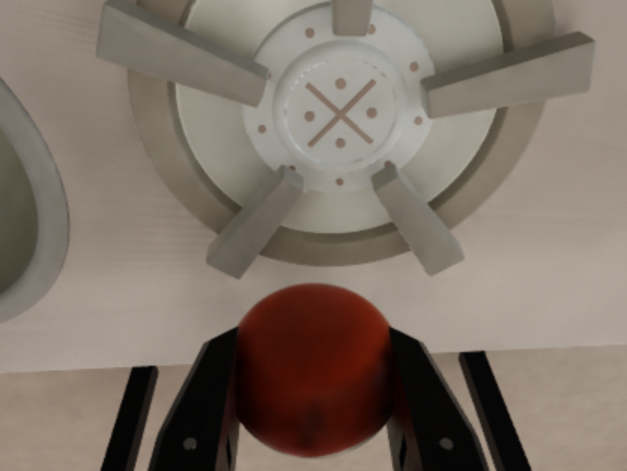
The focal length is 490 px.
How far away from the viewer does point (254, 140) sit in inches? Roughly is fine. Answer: 6 inches
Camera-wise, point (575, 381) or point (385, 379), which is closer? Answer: point (385, 379)
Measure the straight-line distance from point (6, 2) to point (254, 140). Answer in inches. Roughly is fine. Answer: 3 inches
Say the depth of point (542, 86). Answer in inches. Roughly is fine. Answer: 5 inches
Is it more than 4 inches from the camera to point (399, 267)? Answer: yes
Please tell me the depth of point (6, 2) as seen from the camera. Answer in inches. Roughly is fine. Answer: 5 inches
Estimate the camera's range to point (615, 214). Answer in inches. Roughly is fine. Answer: 7 inches
